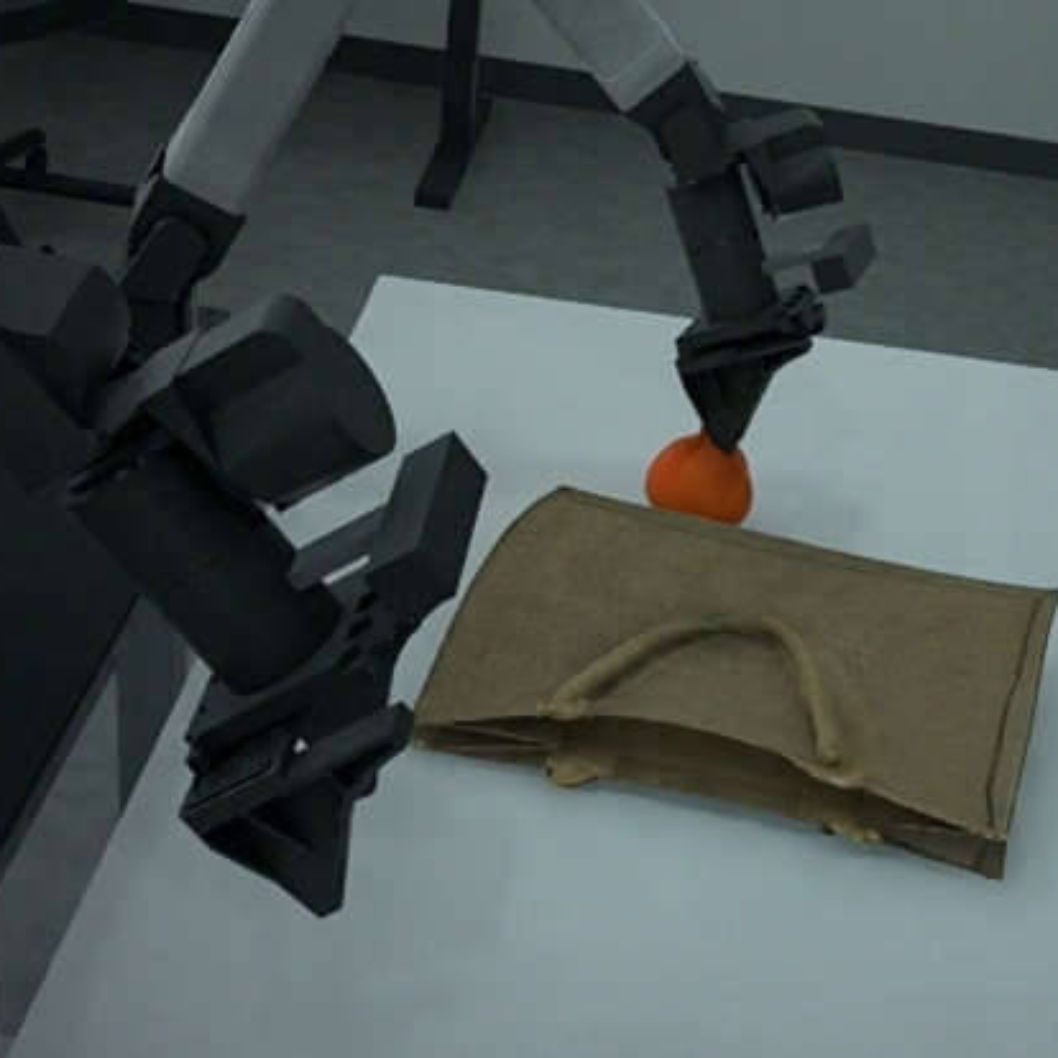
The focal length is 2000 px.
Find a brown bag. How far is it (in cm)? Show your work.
Pixel: (637, 604)
Edge pixels: (455, 614), (1029, 734)
Span in the image = √((1029 − 455)² + (734 − 614)²) = 586 px
Real span ≈ 38.4 cm
Depth = focal length × real span / span in the image = 2000 × 38.4 / 586 = 131.1 cm
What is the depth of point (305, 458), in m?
0.741
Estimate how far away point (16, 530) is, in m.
1.260
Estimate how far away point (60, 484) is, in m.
1.315
